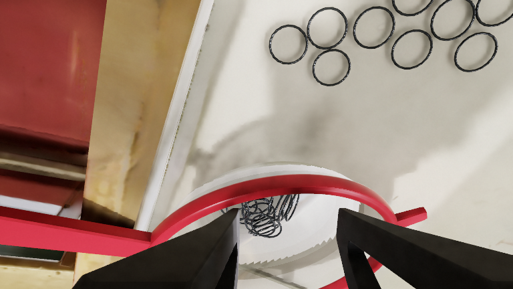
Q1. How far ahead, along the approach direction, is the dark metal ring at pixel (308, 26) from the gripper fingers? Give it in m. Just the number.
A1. 0.04

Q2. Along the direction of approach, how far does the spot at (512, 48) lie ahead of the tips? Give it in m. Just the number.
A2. 0.04

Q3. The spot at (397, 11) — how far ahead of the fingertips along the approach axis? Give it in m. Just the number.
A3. 0.04

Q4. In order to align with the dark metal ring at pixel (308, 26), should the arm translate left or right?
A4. right

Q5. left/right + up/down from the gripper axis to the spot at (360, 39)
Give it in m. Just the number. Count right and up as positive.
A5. +0.04, +0.07

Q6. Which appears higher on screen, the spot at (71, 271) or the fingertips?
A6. The fingertips.

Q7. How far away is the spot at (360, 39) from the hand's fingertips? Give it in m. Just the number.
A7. 0.09

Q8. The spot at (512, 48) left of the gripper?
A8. No.

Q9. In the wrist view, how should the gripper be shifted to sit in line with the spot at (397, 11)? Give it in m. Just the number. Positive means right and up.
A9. +0.05, +0.08

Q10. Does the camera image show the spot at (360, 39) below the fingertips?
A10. No.

